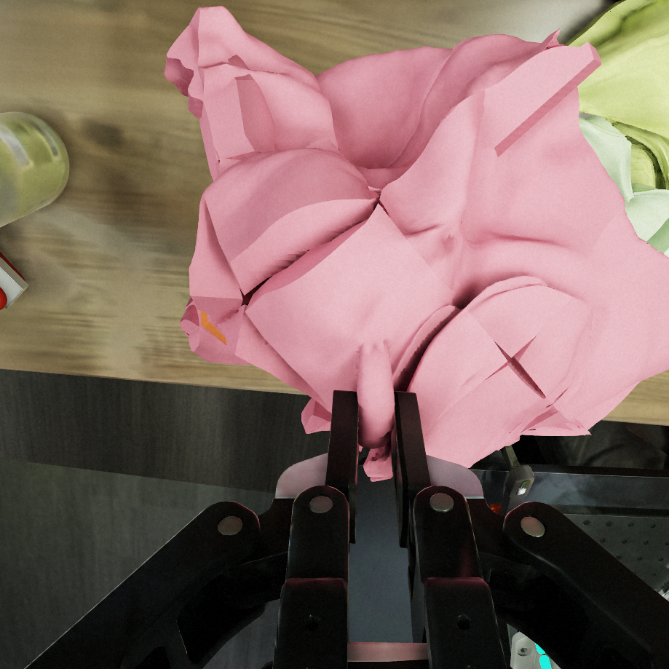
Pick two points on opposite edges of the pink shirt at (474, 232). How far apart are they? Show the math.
Real size: about 13.4 cm
Edge pixels: (195, 250), (631, 222)
Size in the image = sqrt((631 - 195)^2 + (250 - 222)^2) = 437 px
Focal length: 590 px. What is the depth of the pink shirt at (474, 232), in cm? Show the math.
Depth = focal length * real size / size in the image = 590 * 13.4 / 437 = 18.1 cm
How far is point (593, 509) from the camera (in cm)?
65.4
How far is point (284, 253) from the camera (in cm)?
16.8
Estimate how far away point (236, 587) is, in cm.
12.7
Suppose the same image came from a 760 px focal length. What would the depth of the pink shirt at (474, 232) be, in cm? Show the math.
Depth = focal length * real size / size in the image = 760 * 13.4 / 437 = 23.3 cm
